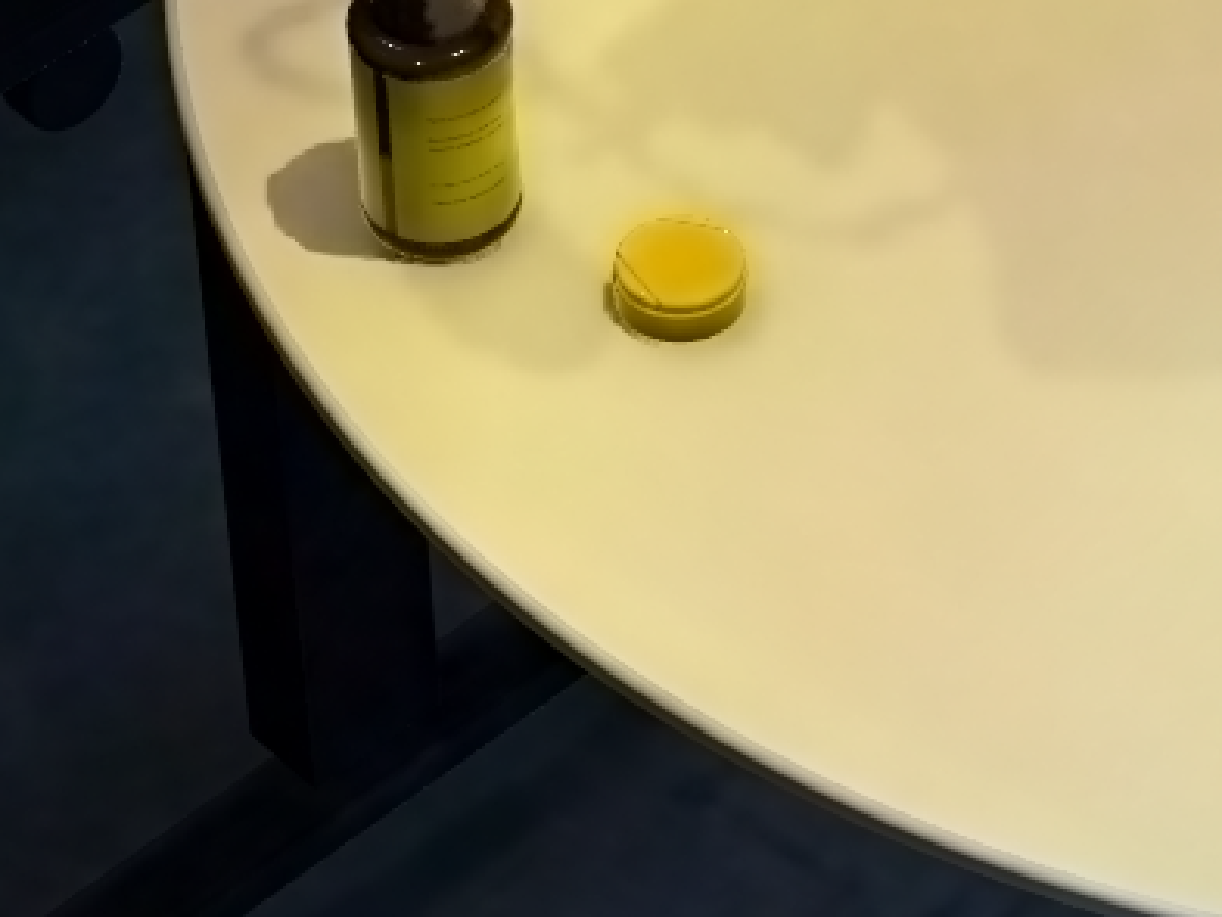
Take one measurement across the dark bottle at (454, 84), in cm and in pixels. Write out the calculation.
Real size ≈ 4.9 cm
Edge pixels: (351, 90), (516, 81)
Apparent size = sqrt((516 - 351)^2 + (90 - 81)^2) = 165 px
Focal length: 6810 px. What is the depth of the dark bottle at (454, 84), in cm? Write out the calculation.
Distance = focal length * real size / apparent size = 6810 * 4.9 / 165 = 202.2 cm
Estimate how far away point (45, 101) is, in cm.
364.7
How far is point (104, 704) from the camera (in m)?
3.363
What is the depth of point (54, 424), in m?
3.514
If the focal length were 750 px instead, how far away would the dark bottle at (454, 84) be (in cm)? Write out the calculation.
Distance = focal length * real size / apparent size = 750 * 4.9 / 165 = 22.3 cm
